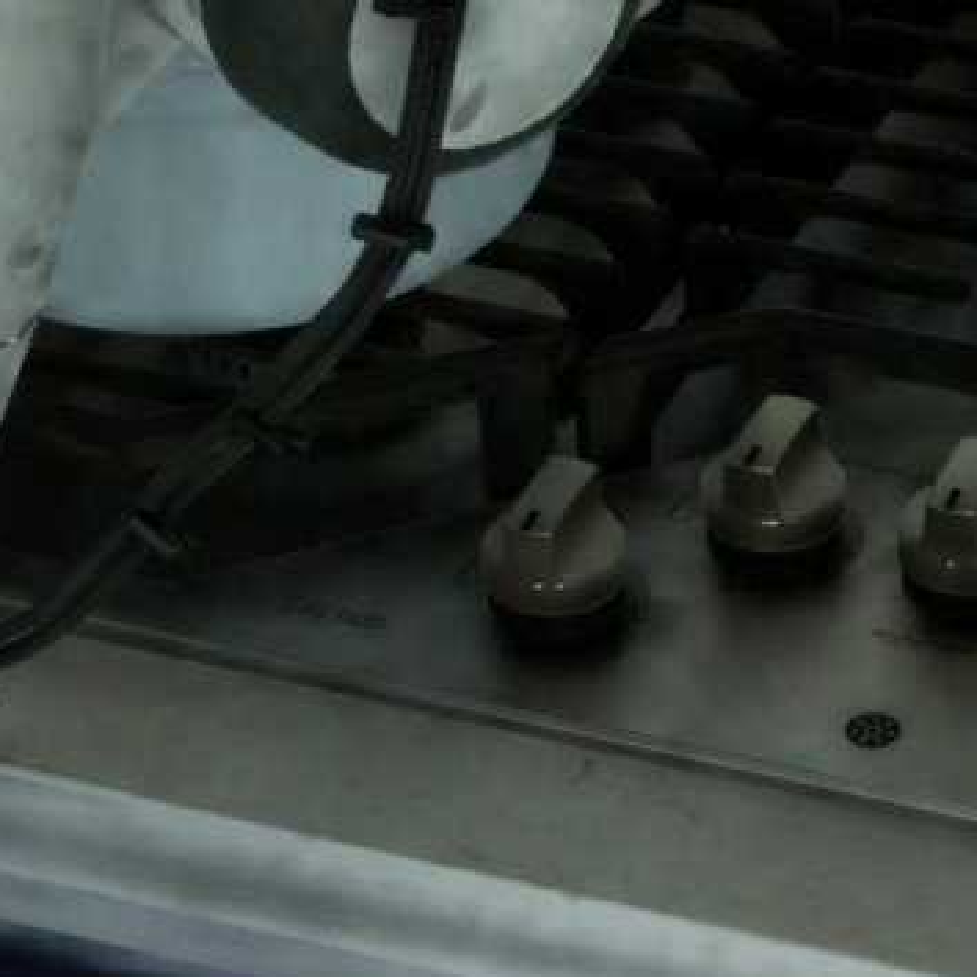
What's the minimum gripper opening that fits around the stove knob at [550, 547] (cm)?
4 centimeters
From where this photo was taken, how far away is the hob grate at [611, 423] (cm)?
238 centimeters
